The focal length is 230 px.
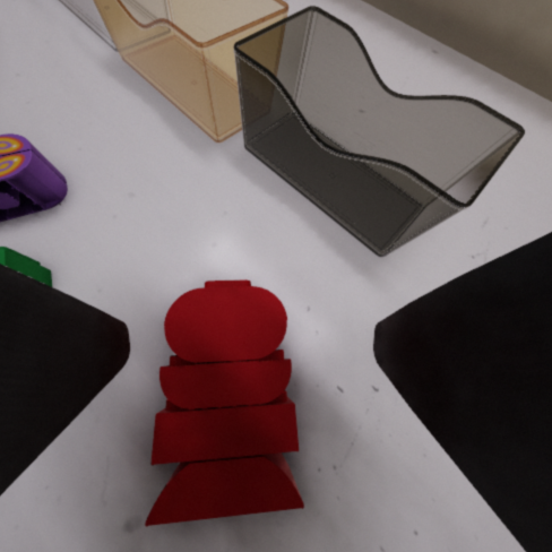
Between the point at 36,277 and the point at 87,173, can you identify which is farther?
the point at 87,173

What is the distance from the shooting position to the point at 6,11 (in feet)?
0.73

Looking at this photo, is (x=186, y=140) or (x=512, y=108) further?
(x=512, y=108)

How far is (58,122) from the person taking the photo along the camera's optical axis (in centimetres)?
18.4

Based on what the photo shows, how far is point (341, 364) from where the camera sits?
0.493ft

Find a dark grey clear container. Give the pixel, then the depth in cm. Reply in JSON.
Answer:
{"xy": [313, 94], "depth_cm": 19.6}

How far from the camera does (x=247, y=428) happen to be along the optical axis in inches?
4.08

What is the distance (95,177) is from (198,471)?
0.692 ft

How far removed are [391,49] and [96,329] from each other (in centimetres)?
40.9

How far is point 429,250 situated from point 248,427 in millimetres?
181

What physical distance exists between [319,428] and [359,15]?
0.47 meters

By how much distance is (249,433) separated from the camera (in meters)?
0.10

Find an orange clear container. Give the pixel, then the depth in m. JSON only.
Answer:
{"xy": [198, 55], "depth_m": 0.135}

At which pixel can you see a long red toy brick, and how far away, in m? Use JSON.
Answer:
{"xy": [267, 423], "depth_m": 0.105}

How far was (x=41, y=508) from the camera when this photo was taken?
10.7cm

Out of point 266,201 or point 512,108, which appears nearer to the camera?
point 266,201

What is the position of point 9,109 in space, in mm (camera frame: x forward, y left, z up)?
(182, 237, 147)

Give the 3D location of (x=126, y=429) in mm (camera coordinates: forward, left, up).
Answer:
(122, 85, -85)

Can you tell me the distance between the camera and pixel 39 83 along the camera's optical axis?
0.20 meters

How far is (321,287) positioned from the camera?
16.6 centimetres
